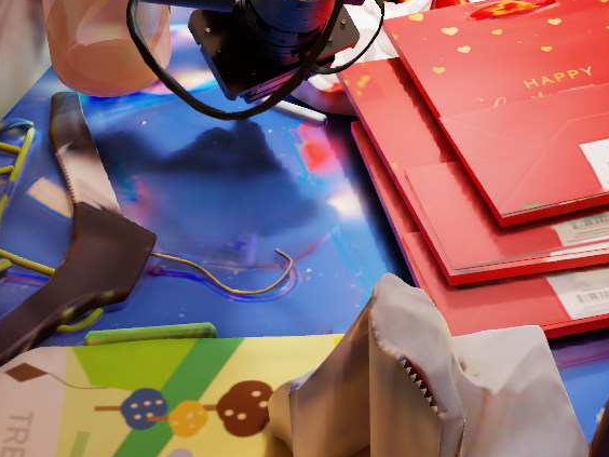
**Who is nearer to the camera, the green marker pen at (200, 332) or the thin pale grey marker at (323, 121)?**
The green marker pen

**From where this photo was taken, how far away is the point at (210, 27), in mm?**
~1172 millimeters

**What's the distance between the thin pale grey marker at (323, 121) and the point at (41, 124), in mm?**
~206 millimeters

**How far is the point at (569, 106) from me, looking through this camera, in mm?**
~1186 millimeters

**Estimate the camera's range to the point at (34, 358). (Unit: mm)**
~1085 millimeters

